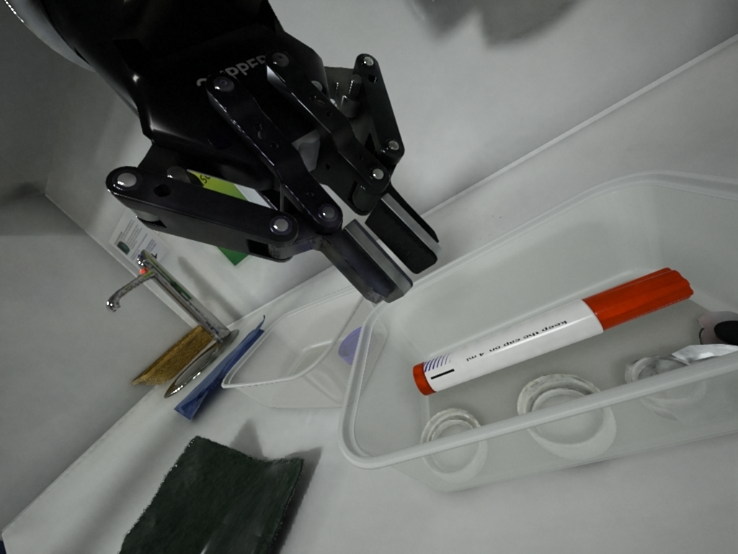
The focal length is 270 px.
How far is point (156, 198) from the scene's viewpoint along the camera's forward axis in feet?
0.28

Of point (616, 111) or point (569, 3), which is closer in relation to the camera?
point (569, 3)

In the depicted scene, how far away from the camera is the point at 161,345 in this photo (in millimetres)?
919

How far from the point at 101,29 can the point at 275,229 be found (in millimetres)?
84

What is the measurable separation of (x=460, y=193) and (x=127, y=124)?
2.434 feet

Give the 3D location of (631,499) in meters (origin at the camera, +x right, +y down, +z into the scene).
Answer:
(0.086, 0.073, 0.089)

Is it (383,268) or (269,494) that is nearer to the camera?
(383,268)

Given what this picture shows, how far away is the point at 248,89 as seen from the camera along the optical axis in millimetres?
109

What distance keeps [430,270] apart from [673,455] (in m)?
0.24

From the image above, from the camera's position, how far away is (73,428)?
2.327 ft

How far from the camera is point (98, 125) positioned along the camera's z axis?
0.64m

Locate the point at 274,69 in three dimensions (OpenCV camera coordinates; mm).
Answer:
(-36, -80, 105)

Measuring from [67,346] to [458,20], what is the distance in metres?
1.16

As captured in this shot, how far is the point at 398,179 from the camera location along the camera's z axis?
19.72 inches

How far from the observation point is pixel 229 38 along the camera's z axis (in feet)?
0.36

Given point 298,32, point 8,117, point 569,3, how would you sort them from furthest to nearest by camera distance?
1. point 8,117
2. point 298,32
3. point 569,3

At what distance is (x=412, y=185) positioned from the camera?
499 mm
